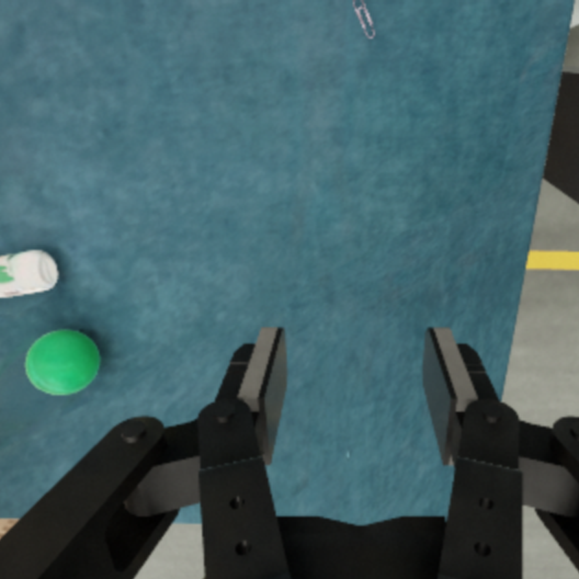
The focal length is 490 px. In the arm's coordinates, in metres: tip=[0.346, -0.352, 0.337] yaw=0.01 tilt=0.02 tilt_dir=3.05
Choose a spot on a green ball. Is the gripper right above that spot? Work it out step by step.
Green ball: pixel (76, 368)
Where the gripper would land: (358, 163)
Error right in the image ~ -0.262 m
Error up in the image ~ -0.178 m
Image right, in the arm's axes = (cos(yaw), sin(yaw)) = (cos(0.01), sin(0.01)) = (1.000, 0.010)
Image up, in the arm's axes = (-sin(yaw), cos(yaw)) = (-0.010, 1.000)
Move = error right * image right + error up * image up = -0.262 * (1.000, 0.010) + (-0.178) * (-0.010, 1.000) = (-0.260, -0.181) m
New position = tip + move = (0.346, -0.352) + (-0.260, -0.181) = (0.086, -0.533) m
Distance to move = sqrt((-0.260)**2 + (-0.181)**2) = 0.317 m
Lined up (within 0.02 m)? 0.317 >= 0.02, so no
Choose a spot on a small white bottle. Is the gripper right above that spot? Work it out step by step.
Small white bottle: pixel (21, 280)
Where the gripper would land: (358, 163)
Error right in the image ~ -0.296 m
Error up in the image ~ -0.094 m
Image right, in the arm's axes = (cos(yaw), sin(yaw)) = (cos(0.01), sin(0.01)) = (1.000, 0.010)
Image up, in the arm's axes = (-sin(yaw), cos(yaw)) = (-0.010, 1.000)
Move = error right * image right + error up * image up = -0.296 * (1.000, 0.010) + (-0.094) * (-0.010, 1.000) = (-0.295, -0.097) m
New position = tip + move = (0.346, -0.352) + (-0.295, -0.097) = (0.051, -0.449) m
Distance to move = sqrt((-0.295)**2 + (-0.097)**2) = 0.311 m
Lined up (within 0.02 m)? 0.311 >= 0.02, so no
